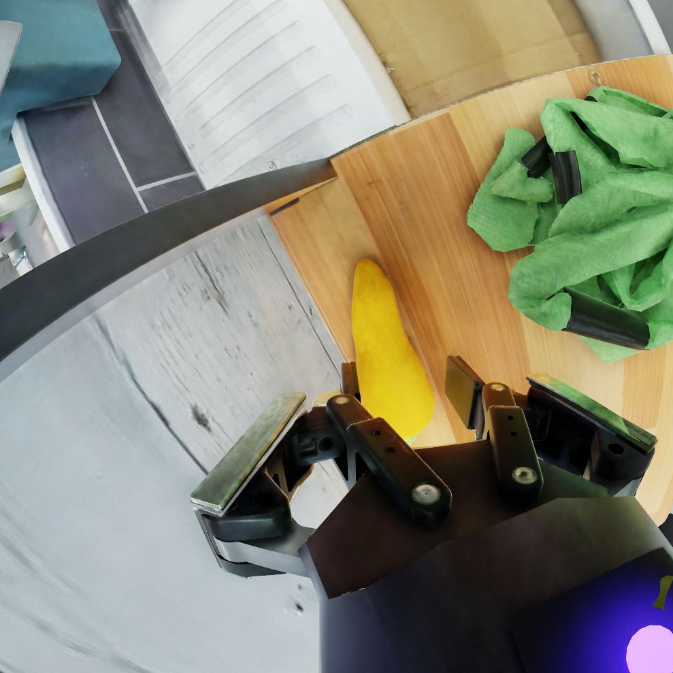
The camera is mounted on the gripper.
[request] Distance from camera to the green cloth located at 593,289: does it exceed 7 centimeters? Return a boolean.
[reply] true
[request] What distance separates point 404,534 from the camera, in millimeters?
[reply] 65 millimeters
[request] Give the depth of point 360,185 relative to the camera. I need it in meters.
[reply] 0.157 meters
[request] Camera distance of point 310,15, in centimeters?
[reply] 11.4 centimeters
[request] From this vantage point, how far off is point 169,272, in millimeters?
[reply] 124 millimeters
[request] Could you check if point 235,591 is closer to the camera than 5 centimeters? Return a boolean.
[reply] false
